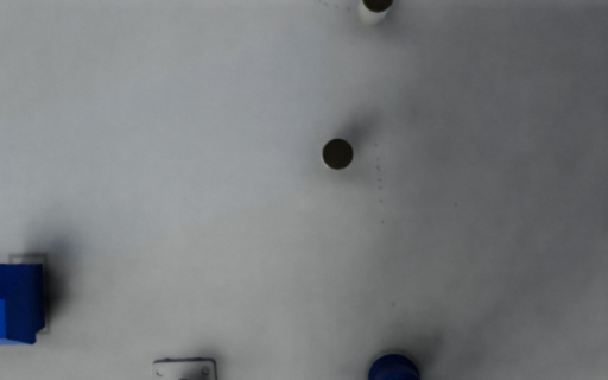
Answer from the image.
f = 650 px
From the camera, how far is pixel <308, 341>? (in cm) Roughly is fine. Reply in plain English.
The depth of pixel <308, 341> is 18 cm.
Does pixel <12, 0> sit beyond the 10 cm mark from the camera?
Yes
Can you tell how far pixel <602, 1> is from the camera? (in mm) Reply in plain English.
Measured from the camera, pixel <602, 1> is 175 mm away.
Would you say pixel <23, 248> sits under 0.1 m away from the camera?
No
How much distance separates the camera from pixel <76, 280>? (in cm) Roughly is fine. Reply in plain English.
The z-distance from the camera to pixel <76, 280> is 18 cm.
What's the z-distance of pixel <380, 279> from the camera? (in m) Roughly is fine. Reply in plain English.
The distance from the camera to pixel <380, 279> is 0.18 m.
